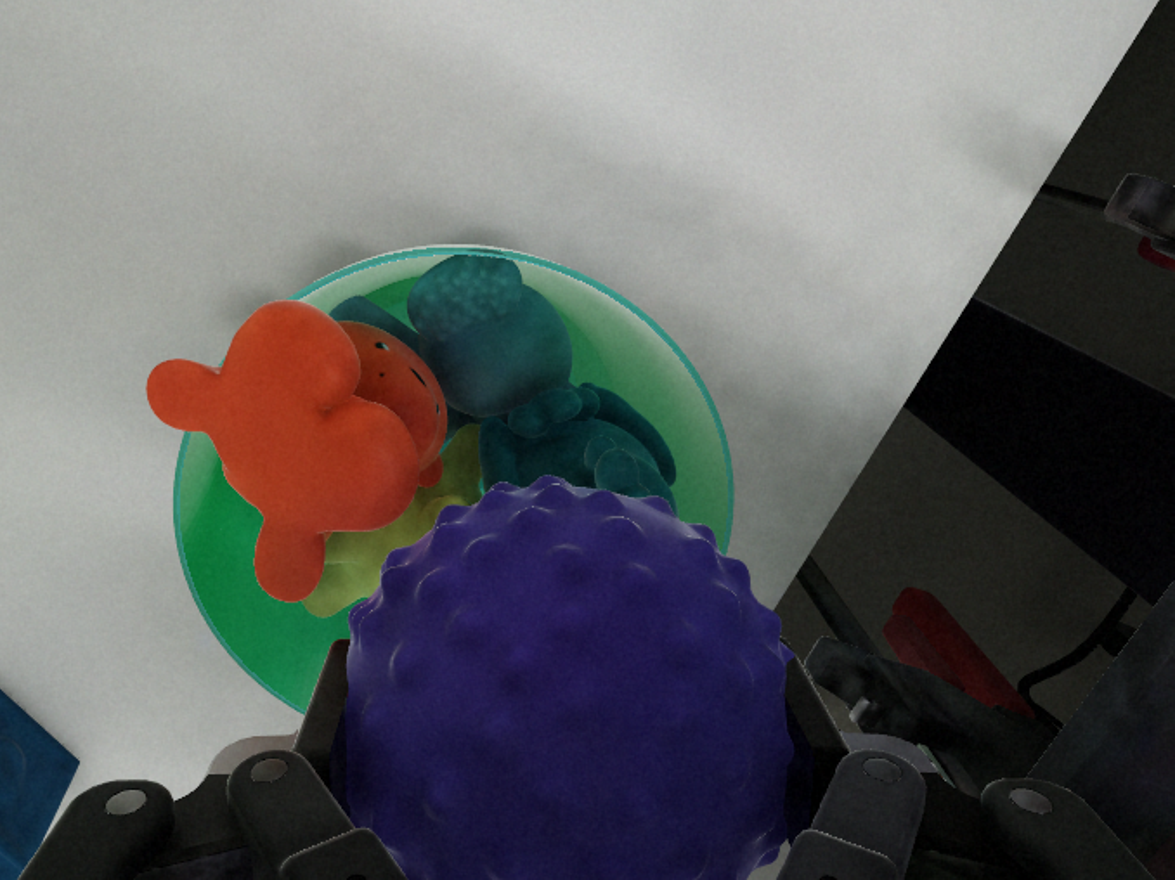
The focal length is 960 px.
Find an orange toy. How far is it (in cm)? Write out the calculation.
Position in the image: (333, 456)
Edge pixels: (247, 318), (377, 530)
Size in the image = √((377 - 247)² + (530 - 318)²) = 249 px
True size ≈ 5.6 cm
Distance from the camera = focal length · true size / size in the image = 960 · 5.6 / 249 = 21.6 cm
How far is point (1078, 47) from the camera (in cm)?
31.1
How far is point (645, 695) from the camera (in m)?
0.140
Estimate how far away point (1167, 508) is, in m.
0.363
